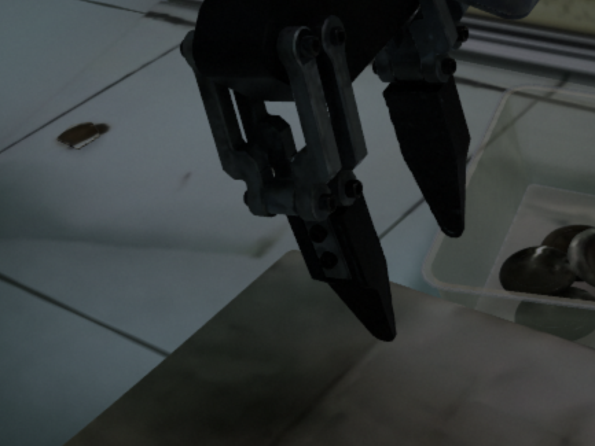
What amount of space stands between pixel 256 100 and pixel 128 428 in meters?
0.147

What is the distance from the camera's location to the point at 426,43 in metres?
0.348

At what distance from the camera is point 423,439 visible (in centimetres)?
37.6

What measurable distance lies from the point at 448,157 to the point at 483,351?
7.9 centimetres

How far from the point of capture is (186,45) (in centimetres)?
29.9

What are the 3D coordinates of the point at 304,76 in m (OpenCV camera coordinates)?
(0.002, -0.037, 0.284)

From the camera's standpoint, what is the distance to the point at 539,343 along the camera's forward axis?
405 millimetres

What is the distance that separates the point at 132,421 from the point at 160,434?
0.044 feet

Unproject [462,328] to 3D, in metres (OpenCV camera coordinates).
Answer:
(0.061, 0.039, 0.419)

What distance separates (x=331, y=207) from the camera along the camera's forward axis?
305mm

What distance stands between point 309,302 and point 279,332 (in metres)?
0.020

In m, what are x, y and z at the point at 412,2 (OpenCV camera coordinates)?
(0.034, -0.066, 0.336)

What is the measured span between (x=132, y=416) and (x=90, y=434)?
1.6 centimetres

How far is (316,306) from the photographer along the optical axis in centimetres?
44.5

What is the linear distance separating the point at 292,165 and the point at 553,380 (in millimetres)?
143

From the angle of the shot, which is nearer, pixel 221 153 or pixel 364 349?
pixel 221 153

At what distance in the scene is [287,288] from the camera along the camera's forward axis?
457mm

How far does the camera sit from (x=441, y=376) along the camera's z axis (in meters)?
0.400

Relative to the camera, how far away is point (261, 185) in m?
0.312
